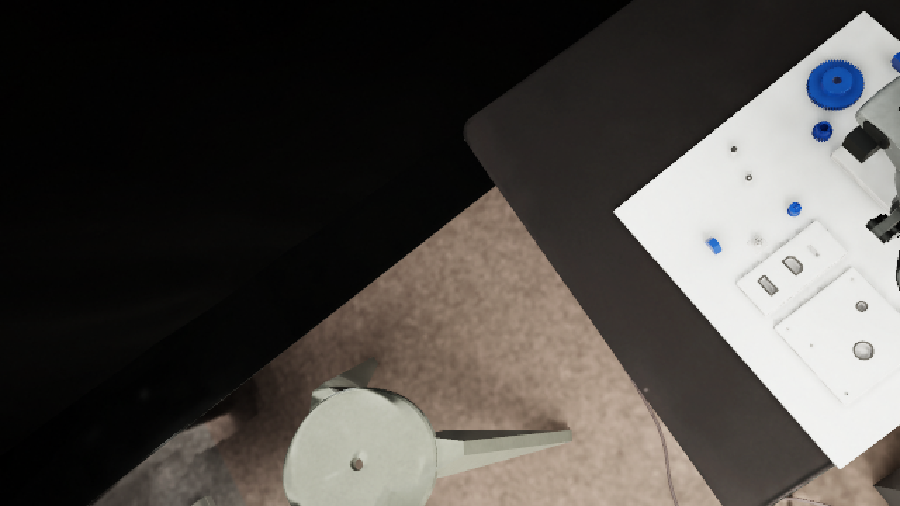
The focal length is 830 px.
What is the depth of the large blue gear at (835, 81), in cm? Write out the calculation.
True span: about 6.3 cm
Edges: (835, 60), (835, 111)
Span in the image = 111 - 60 = 51 px
Depth = focal length * true span / span in the image = 830 * 6.3 / 51 = 102.5 cm
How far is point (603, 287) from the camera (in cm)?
101.3
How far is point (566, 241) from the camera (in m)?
1.039
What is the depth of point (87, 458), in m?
2.010
